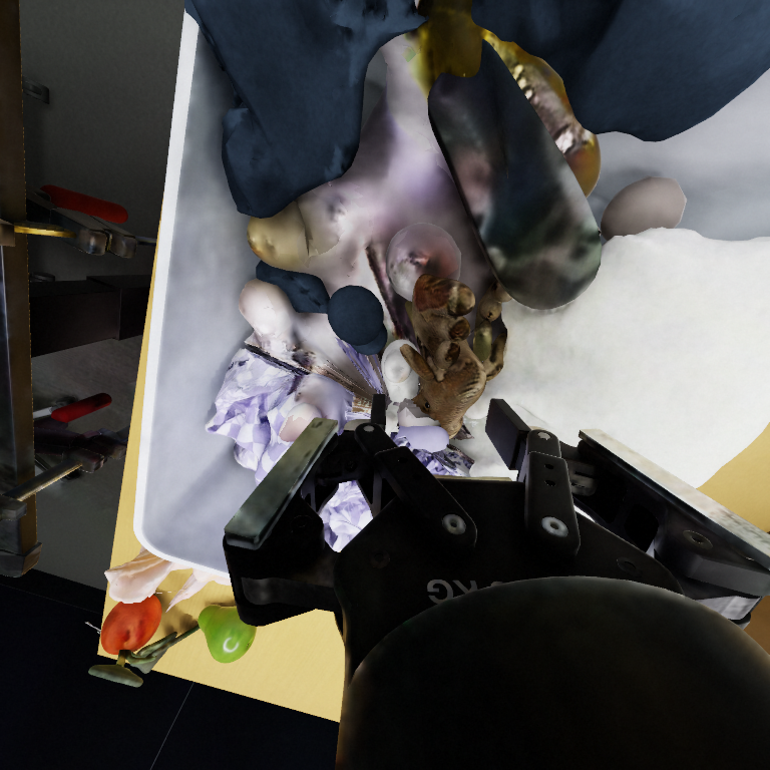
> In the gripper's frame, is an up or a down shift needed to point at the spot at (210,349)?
You'd move up.
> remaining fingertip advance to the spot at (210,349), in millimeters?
Roughly 36 mm.
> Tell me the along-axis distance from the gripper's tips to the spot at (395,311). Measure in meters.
Around 0.119 m forward.
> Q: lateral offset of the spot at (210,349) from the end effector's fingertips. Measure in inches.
Just about 5.9 in left.
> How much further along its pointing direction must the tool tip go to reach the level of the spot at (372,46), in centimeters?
Roughly 2.1 cm ahead of the tips.
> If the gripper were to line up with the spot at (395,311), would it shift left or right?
left
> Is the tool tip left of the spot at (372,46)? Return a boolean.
False
